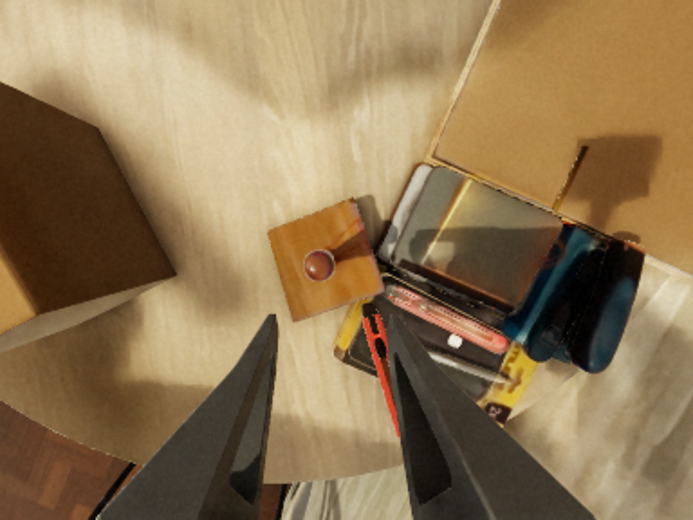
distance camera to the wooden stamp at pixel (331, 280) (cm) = 24
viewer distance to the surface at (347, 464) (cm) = 28
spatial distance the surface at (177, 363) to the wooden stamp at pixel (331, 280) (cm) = 17
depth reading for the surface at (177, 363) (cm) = 25
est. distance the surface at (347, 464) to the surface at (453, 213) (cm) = 26
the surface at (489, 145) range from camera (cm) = 23
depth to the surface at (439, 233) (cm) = 24
